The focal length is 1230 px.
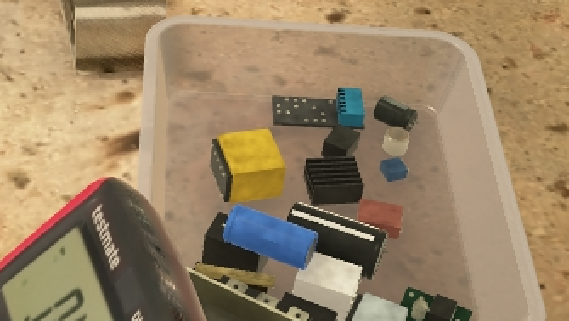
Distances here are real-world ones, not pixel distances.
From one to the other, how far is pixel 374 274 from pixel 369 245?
0.019m

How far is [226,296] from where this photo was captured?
1.618 feet

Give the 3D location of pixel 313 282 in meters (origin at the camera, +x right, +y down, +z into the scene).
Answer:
(0.012, 0.051, 0.515)

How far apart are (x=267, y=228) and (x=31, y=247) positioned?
0.432 feet

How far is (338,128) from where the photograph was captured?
60.3 centimetres

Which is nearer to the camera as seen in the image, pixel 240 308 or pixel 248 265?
pixel 240 308

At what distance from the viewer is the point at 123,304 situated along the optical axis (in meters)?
0.373

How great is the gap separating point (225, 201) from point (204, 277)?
0.263 feet

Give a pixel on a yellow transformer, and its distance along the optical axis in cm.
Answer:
(231,158), 56.3 cm

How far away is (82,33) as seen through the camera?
2.006 feet

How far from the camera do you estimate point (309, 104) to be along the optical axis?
626 mm

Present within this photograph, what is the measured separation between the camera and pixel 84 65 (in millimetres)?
626

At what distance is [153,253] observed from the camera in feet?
1.243

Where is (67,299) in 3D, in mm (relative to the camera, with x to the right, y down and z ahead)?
(-69, 44, 386)

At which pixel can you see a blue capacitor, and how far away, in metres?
[272, 242], 0.511 metres

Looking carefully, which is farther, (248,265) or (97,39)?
(97,39)

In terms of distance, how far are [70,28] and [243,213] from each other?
17.7cm

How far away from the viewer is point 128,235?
385 millimetres

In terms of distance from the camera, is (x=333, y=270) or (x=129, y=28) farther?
(x=129, y=28)
